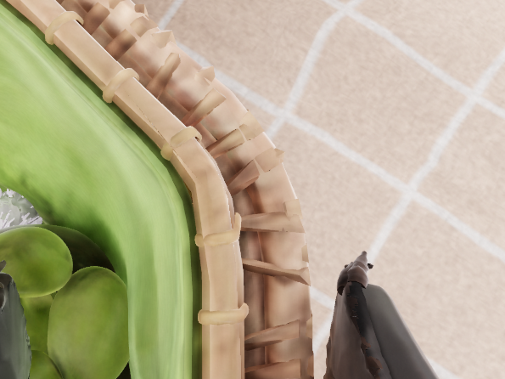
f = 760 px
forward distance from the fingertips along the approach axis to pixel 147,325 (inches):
0.3
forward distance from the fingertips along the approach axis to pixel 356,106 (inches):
4.6
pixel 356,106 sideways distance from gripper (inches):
2.2 to the right
